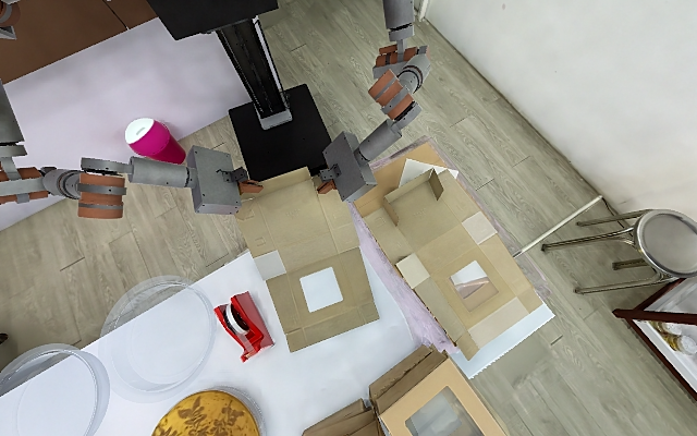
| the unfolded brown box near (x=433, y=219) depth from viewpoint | 74.5 centimeters. |
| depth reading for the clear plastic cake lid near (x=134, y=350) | 71.1 centimeters. |
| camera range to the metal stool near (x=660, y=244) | 109.6 centimeters. |
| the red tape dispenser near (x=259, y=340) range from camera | 66.8 centimeters. |
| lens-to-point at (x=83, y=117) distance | 140.4 centimeters. |
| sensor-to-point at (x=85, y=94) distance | 132.3 centimeters. |
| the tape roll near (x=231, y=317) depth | 62.8 centimeters. |
